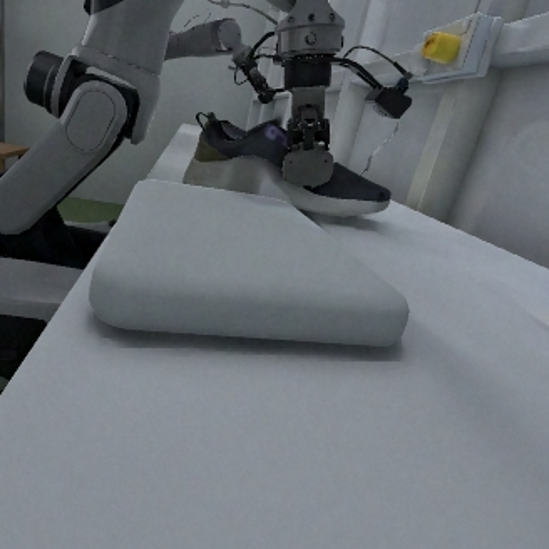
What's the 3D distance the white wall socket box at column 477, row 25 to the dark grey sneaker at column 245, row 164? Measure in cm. Approx. 45.2cm
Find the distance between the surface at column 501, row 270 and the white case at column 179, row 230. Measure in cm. Approx. 36.6cm
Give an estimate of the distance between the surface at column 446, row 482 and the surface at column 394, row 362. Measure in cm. Approx. 6.3cm
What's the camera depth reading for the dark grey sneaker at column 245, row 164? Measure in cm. Approx. 41.5cm
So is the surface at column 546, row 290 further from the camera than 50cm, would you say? Nope
